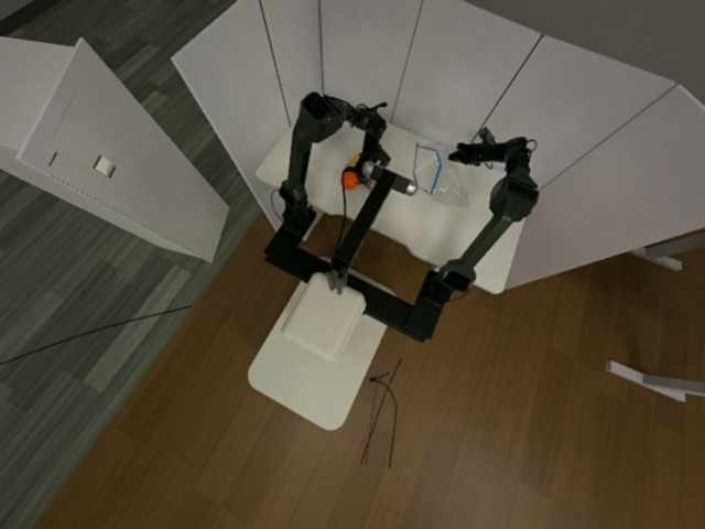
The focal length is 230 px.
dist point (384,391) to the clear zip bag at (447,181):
129.5 centimetres
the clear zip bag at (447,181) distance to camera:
91.5 centimetres
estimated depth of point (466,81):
88.2 centimetres
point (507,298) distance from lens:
170.7 centimetres
